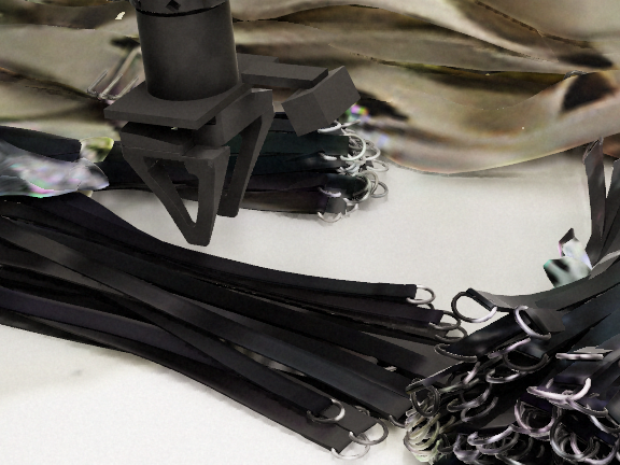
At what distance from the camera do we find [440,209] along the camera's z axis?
122.0 centimetres

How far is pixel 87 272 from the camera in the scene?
109.5cm

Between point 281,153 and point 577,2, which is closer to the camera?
point 281,153

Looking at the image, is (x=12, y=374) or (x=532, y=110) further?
(x=532, y=110)

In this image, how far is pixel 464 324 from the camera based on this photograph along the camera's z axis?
3.584 ft

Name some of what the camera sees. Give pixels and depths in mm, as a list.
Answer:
- black ringed strap (412, 316): 1069 mm

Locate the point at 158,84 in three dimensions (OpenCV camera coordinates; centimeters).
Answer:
(-9.1, -8.9, 104.9)

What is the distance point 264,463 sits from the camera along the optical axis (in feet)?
3.169

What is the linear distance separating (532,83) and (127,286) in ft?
1.263

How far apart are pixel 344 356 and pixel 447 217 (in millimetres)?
211

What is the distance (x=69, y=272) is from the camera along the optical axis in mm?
1098

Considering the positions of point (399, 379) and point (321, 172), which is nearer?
point (399, 379)

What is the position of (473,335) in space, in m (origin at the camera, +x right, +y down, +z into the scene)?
(0.086, 0.054, 0.925)

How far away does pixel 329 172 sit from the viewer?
48.30 inches

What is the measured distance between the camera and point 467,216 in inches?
47.68

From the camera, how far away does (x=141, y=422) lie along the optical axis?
3.269ft

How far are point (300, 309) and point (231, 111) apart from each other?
5.22 inches
